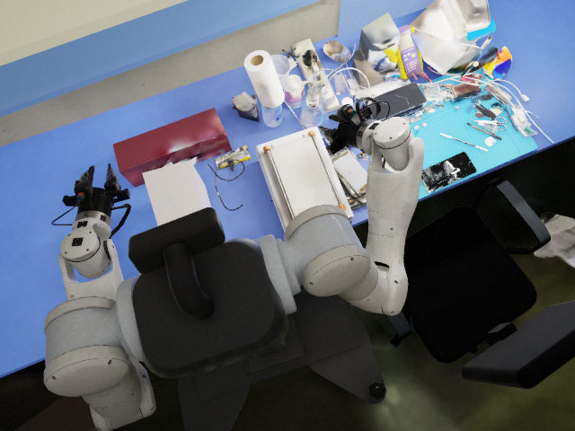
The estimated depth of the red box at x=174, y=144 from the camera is 4.0 feet.
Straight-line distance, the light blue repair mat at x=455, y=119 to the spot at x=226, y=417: 4.4 feet.
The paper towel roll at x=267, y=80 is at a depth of 3.7 feet.
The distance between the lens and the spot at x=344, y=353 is 5.7 feet.
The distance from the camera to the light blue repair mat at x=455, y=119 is 4.4 feet.
